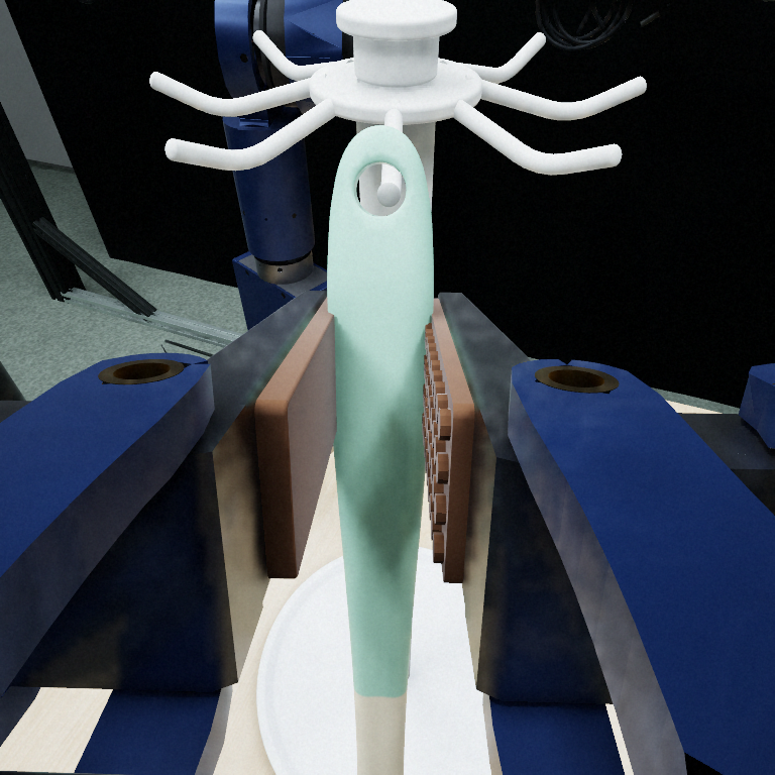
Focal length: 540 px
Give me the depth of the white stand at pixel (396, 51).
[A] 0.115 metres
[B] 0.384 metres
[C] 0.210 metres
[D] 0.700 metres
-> [A] 0.115 metres
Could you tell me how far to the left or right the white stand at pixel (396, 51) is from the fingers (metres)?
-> Right: 0.002 metres.
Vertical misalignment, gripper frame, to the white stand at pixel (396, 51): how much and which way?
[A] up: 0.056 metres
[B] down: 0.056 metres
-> [A] up: 0.056 metres
